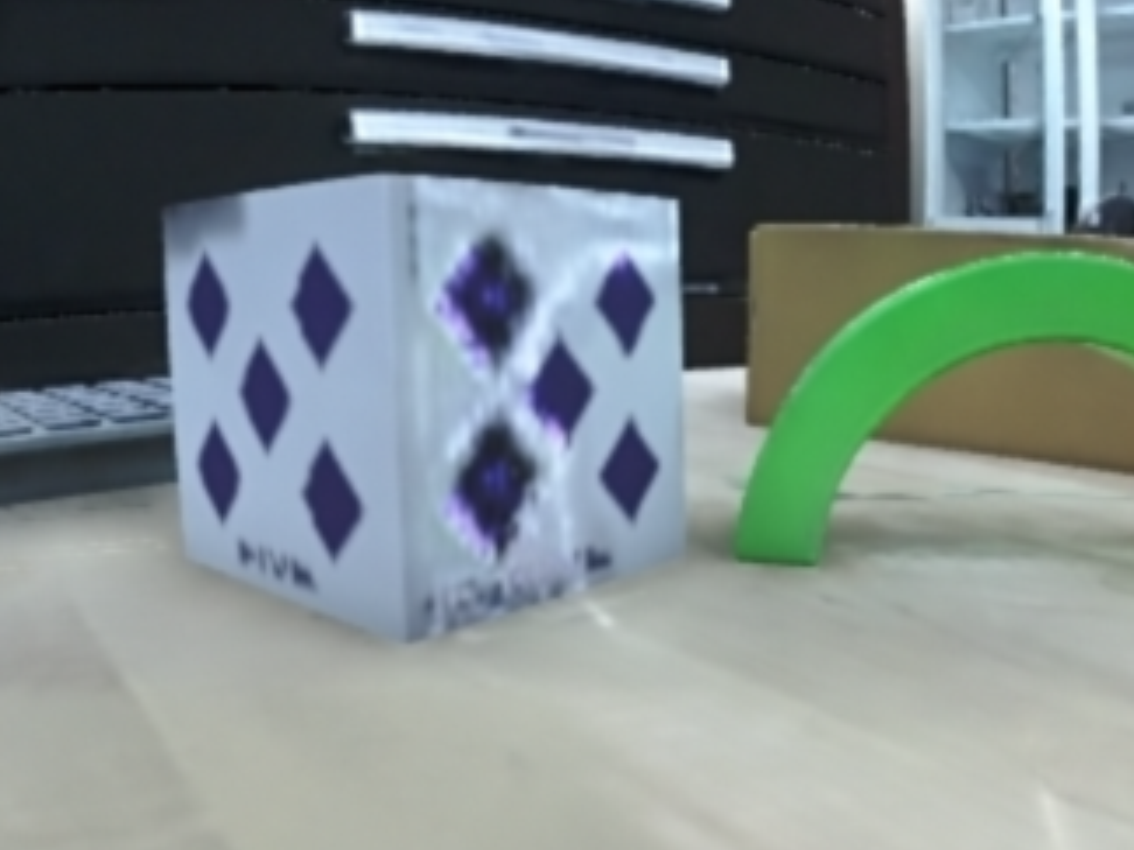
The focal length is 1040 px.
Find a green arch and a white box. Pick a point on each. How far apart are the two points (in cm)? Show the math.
Green arch: pixel (778, 508), depth ≈ 21.5 cm
White box: pixel (330, 404), depth ≈ 17.8 cm
Difference in the image plane ≈ 9.0 cm
Depth difference = 21.5 - 17.8 = 3.7 cm
Distance = √(difference in the image plane² + depth difference²) = √(9.0² + 3.7²) = 9.7 cm
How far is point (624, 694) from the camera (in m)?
0.153
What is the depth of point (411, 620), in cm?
17.4
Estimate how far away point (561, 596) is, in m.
0.200
